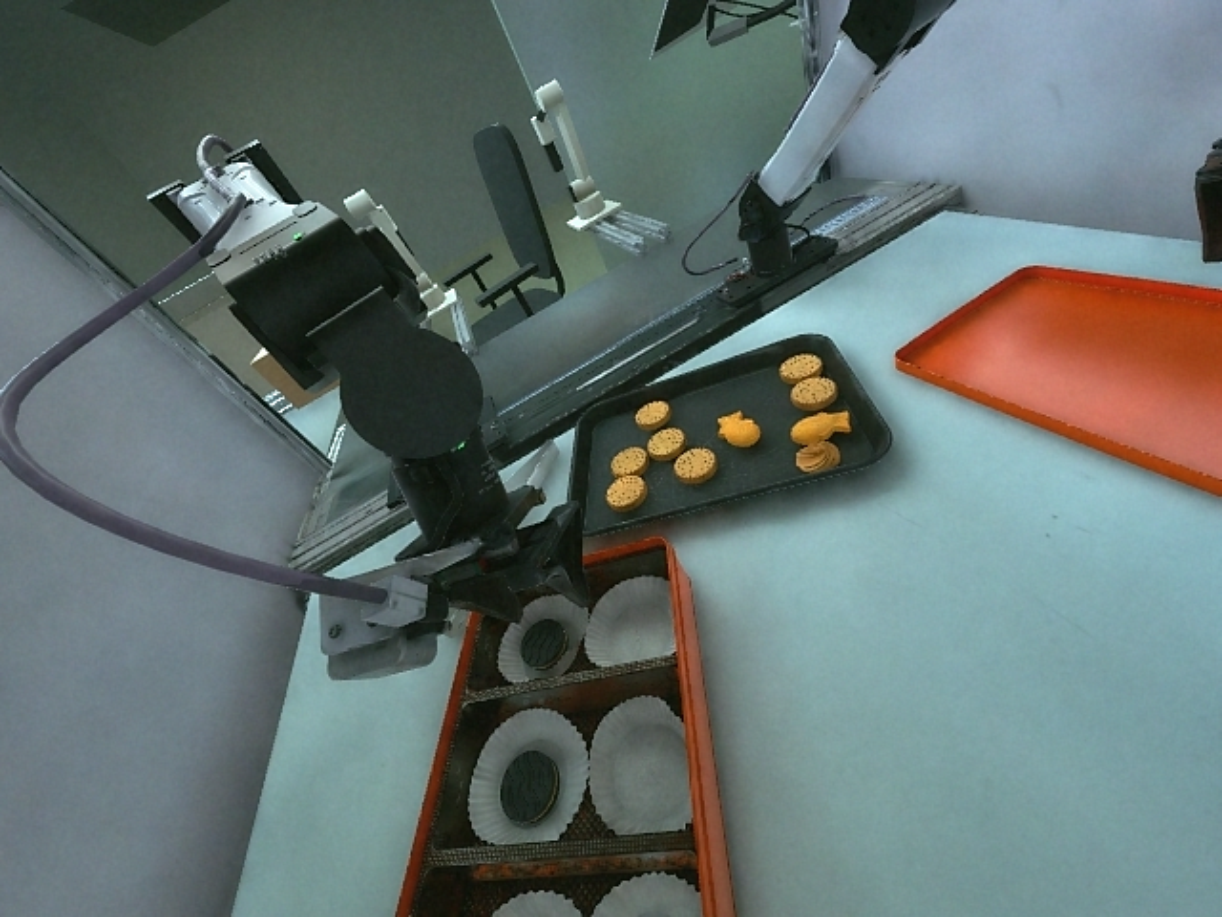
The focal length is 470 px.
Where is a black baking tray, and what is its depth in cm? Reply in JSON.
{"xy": [699, 417], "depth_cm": 60.4}
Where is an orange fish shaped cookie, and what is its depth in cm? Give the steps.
Pixel: (820, 430)
Edge pixels: (792, 436), (849, 417)
Span in pixels = sqrt((849 - 792)**2 + (436 - 417)**2) = 60 px
Real span ~ 6.0 cm
Depth = focal length * real span / span in pixels = 470 * 6.0 / 60 = 47.0 cm
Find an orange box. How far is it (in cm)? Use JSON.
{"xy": [703, 816], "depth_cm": 27.2}
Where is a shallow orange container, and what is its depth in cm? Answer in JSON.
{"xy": [1043, 346], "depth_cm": 46.9}
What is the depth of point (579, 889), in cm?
31.2
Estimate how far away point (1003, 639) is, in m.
0.316
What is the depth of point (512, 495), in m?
0.319
